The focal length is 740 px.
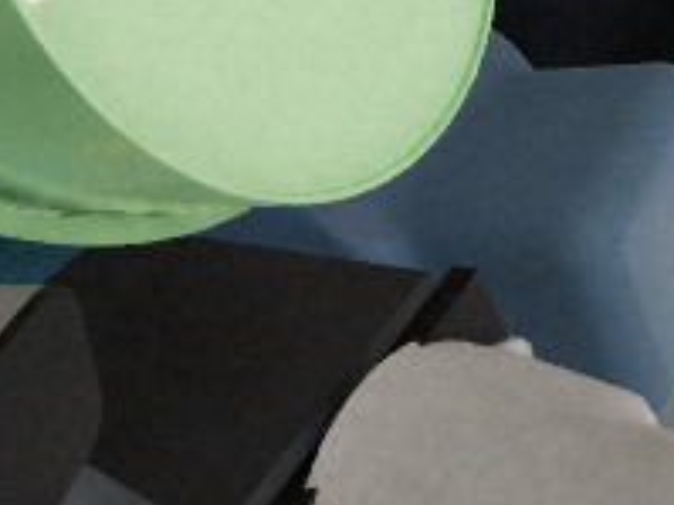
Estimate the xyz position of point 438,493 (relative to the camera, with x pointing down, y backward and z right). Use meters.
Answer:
(0.082, -0.274, 0.039)

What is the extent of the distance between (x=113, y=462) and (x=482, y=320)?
17.3 cm

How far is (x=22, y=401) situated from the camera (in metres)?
0.080

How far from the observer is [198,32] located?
12.3cm

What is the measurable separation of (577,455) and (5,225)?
0.630 feet

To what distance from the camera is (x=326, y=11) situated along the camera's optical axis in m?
0.140

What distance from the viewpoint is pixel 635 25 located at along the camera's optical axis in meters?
0.578

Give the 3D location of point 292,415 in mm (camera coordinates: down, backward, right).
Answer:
(63, -322, -14)

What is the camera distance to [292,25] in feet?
0.445

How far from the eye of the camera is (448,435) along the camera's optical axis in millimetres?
286

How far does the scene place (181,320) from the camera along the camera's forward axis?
424mm

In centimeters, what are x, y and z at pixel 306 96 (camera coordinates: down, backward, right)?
(-3.0, -14.0, -0.5)

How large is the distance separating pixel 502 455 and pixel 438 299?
0.311 feet

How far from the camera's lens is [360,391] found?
1.025 feet

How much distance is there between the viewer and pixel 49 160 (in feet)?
0.458
